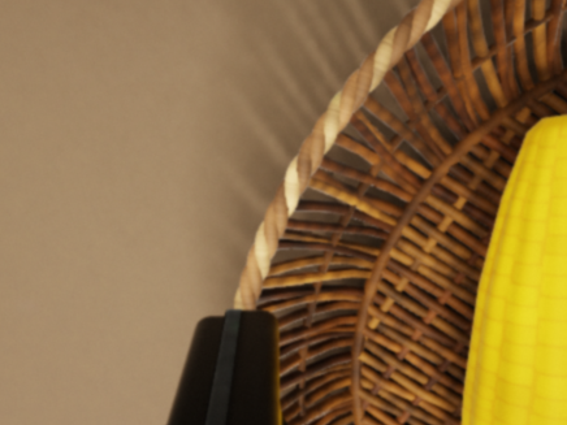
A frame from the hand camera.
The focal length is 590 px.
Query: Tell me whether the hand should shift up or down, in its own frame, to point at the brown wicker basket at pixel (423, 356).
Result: It's down in the gripper's frame.
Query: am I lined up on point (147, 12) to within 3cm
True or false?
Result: false
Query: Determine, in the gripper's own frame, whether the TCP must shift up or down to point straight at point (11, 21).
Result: Go up.
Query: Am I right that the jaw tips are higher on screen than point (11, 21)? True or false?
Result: False.
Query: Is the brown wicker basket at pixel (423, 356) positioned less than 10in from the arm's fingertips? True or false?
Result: true
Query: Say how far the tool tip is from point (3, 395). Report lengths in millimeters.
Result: Point (3, 395) is 157mm away.
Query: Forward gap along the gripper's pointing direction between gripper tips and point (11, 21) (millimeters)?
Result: 116mm more.
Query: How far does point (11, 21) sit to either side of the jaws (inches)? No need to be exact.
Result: 3in to the left, roughly.
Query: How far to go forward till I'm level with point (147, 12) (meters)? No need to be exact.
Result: Point (147, 12) is 0.11m ahead.
